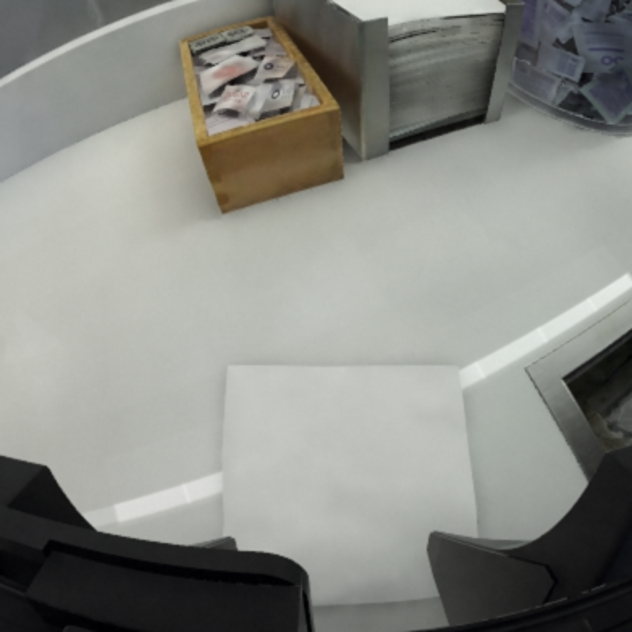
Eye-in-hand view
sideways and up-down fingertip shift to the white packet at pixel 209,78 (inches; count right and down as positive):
-3.4, -8.3
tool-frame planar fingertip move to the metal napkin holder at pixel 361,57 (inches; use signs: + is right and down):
0.7, -8.2
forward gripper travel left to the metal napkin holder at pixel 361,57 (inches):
5.4
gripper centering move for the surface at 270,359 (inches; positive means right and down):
-1.3, -1.5
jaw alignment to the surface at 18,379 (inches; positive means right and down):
-8.1, -0.7
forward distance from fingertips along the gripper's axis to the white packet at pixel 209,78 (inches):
7.2
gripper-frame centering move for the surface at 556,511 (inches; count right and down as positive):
4.4, 0.7
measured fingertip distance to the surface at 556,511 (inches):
4.6
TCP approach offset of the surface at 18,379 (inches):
3.4
